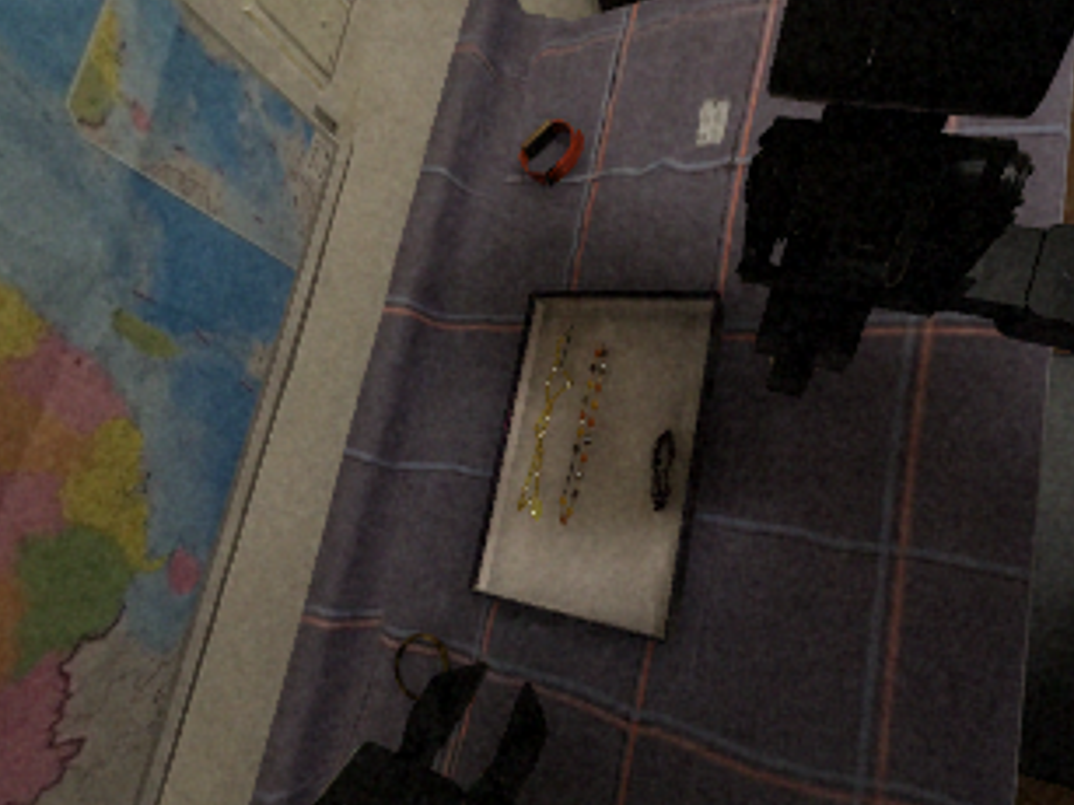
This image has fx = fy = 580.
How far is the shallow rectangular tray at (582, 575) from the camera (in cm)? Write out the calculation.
Real size ~ 31.9 cm
Edges: (571, 619), (621, 291)
Size in the image = sqrt((621 - 571)**2 + (619 - 291)**2) = 332 px
Depth = focal length * real size / size in the image = 580 * 31.9 / 332 = 55.7 cm
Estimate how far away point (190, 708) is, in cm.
51.6
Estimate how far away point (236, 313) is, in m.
0.508
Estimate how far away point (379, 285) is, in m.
0.655
